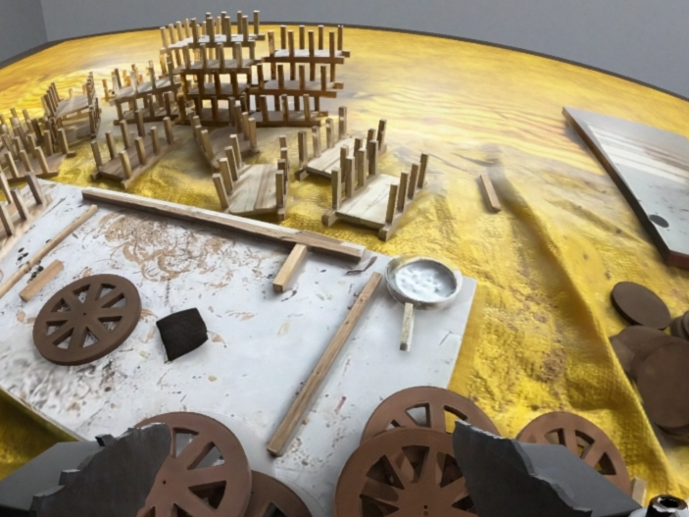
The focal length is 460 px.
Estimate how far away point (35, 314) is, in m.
0.462
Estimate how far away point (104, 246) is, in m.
0.547
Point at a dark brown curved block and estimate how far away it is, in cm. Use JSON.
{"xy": [174, 338], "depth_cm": 42.3}
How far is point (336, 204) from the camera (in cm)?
59.6
